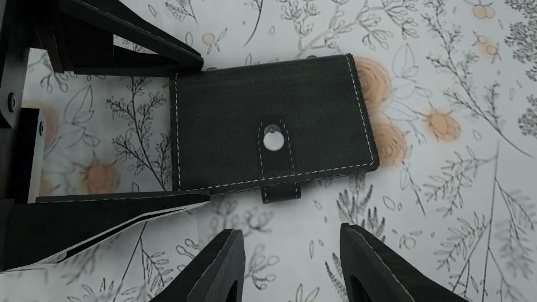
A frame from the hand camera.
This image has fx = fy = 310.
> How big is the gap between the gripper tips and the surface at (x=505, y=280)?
Distance from the claw tips to the surface at (x=505, y=280) is estimated at 14.1 cm.
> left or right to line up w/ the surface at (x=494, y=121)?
Relative to the gripper, the surface at (x=494, y=121) is on the right.
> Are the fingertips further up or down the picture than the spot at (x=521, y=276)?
The fingertips are further up in the picture.
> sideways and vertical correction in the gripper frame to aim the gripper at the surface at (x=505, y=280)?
To line the gripper up with the surface at (x=505, y=280) in its own frame, it should move 11.7 cm to the right and 6.9 cm down.
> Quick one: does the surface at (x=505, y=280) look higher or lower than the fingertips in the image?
The surface at (x=505, y=280) is lower in the image.
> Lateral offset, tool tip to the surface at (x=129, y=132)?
The TCP must translate sideways to align with the surface at (x=129, y=132), by 9.1 cm to the left.
